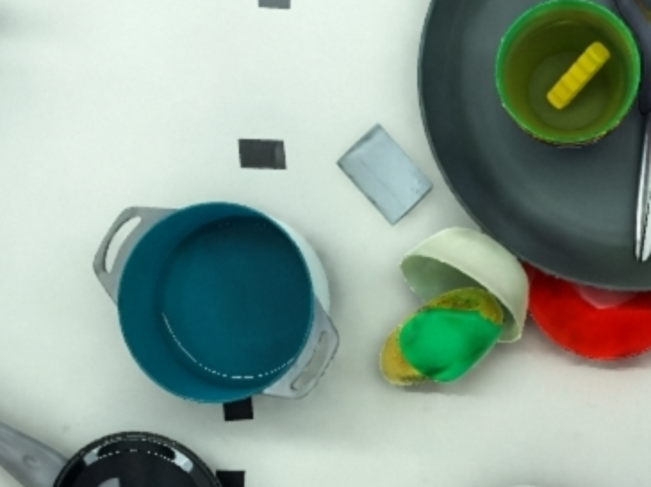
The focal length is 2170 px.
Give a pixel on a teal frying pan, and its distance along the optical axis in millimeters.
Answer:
(6,445), 1300 millimeters

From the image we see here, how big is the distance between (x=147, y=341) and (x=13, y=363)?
10.5 centimetres

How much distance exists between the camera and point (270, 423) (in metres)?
1.302

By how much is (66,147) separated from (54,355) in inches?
5.00

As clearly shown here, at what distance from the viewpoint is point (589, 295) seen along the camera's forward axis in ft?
4.148

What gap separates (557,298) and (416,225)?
0.096m

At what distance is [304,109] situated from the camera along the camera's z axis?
4.275 ft

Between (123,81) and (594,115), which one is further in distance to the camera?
(123,81)

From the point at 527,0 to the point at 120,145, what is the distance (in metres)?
0.262

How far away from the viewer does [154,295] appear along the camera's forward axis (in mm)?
1305

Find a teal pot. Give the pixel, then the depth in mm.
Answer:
(191, 313), 1308 mm

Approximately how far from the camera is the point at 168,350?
1.302 m

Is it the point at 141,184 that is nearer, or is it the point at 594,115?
the point at 594,115

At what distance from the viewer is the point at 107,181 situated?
1321 mm

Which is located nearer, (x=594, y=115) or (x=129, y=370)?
(x=594, y=115)

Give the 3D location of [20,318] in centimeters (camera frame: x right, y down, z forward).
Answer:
(-18.6, 4.6, 132.7)

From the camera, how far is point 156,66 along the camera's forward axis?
4.324 feet

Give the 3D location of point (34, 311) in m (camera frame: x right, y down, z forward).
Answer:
(-0.177, 0.041, 1.326)

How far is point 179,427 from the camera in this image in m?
1.310
